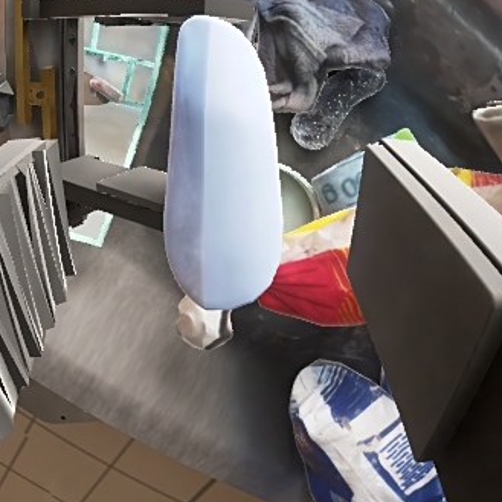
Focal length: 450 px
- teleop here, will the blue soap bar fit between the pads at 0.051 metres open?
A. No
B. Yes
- B
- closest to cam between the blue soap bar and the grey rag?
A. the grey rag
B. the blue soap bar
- B
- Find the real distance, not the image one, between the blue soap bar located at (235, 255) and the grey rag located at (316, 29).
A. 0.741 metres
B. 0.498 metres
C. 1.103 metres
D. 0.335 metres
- D
